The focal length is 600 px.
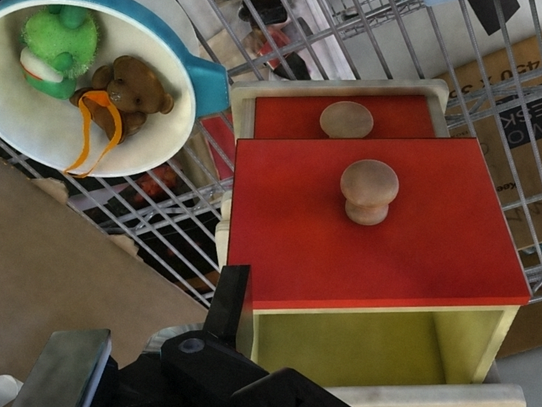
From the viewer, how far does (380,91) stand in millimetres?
401

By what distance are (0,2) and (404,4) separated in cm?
23.0

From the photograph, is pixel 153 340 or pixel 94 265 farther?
pixel 94 265

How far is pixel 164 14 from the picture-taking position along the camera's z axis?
337 millimetres

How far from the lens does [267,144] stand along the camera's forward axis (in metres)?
0.284

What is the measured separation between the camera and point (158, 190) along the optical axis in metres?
0.966

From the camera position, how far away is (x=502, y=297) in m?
0.223

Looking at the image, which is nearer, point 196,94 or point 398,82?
point 196,94

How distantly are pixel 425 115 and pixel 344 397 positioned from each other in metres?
0.197

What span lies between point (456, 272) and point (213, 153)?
0.471 metres

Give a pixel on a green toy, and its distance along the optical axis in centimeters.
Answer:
(61, 33), 35.5 centimeters

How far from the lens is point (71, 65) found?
1.191ft

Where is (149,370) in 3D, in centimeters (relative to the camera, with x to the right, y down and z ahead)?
(-2.3, 3.1, 11.7)

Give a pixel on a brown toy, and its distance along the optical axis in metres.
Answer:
(131, 98), 0.383 metres

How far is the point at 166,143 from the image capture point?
0.388 metres

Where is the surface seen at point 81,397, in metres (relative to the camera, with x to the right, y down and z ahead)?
(-0.028, 0.029, 0.093)

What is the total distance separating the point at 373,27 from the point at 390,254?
2.875 ft

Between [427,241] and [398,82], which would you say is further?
[398,82]

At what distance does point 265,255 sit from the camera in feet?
0.788
